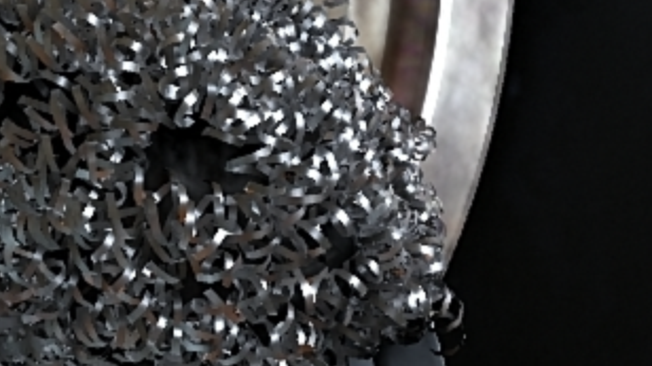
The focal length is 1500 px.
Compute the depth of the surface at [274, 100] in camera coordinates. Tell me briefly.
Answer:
About 4.4 inches from the camera.
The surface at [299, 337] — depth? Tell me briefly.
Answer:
Its depth is about 4.6 inches.
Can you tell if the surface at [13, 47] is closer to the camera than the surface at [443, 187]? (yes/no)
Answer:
Yes
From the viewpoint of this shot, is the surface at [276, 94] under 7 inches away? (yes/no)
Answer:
Yes
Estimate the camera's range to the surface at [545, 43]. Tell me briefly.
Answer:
7.9 inches, roughly.
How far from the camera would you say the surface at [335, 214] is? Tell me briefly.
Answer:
It's roughly 4.4 inches from the lens.
